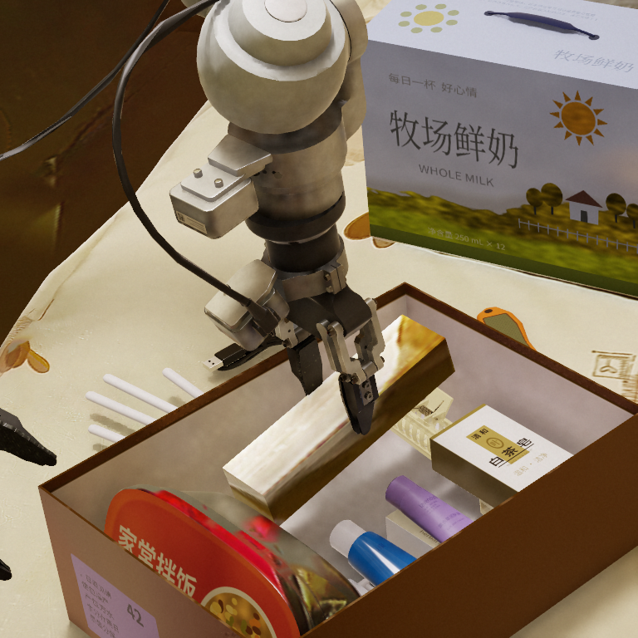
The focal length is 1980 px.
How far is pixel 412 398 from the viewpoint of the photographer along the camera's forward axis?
1.442m

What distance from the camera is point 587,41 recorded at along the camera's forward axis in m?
1.625

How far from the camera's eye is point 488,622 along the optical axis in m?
1.322

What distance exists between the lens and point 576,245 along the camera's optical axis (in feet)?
5.490

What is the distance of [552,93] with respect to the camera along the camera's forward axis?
1.602m

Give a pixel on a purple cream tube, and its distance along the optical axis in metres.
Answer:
[413, 498], 1.406 metres

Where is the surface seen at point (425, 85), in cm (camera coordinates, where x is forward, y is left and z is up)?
(166.2, -9.0, 19.6)

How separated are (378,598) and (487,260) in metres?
0.559

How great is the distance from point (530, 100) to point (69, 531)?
0.546 meters

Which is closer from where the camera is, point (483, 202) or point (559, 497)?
point (559, 497)

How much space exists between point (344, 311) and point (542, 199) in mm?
388

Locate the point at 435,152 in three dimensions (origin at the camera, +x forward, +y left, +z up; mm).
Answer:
(1697, -100, 143)

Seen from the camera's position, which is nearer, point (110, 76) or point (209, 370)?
point (110, 76)

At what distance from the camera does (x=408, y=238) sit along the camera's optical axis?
1.768 metres

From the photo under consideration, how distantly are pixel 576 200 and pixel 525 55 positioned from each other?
0.129 m

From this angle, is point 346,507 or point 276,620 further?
point 346,507

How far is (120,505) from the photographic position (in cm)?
135.7

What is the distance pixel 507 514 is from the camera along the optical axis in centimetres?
129.3
